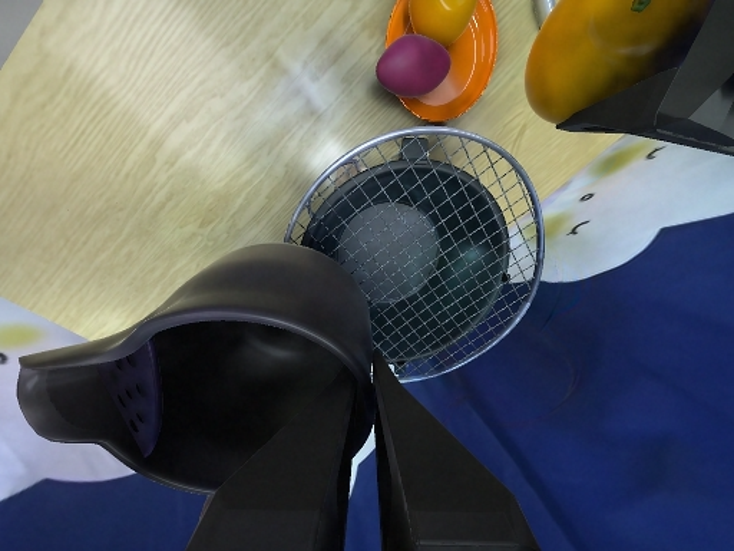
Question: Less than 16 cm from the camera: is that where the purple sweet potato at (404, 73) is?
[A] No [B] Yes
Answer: A

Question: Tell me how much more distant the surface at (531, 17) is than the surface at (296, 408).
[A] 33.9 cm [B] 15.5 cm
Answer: B

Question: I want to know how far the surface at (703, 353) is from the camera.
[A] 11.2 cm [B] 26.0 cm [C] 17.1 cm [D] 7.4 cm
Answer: C

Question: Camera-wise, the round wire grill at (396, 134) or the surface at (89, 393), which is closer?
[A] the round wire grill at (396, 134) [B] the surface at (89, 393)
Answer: B

